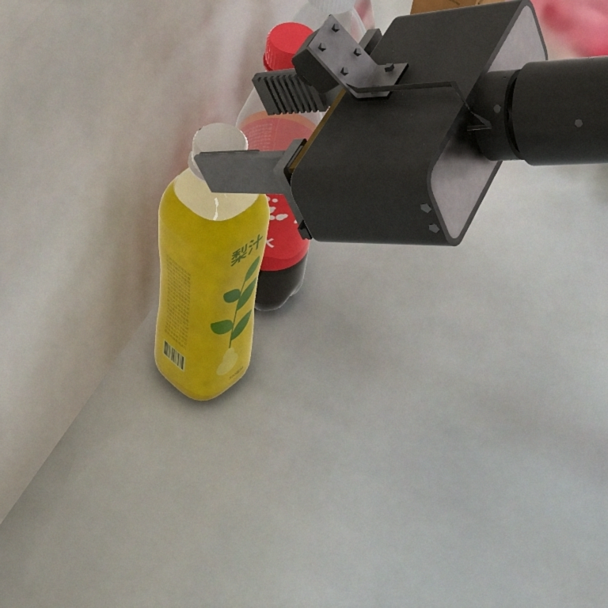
(1) What's the straight distance from the yellow drink bottle at (187, 339) over to point (149, 362)?
Solution: approximately 7.3 cm
(2) I need the actual distance from point (477, 473) to point (306, 247), not the on-screen one.
Solution: approximately 18.8 cm
(3) Camera-to-yellow drink bottle at (187, 339) range?
Solution: approximately 80.6 cm
(4) depth from camera for point (485, 405)
Solution: approximately 87.8 cm
(5) Point (137, 579) to point (283, 397), how far?
Solution: approximately 16.2 cm
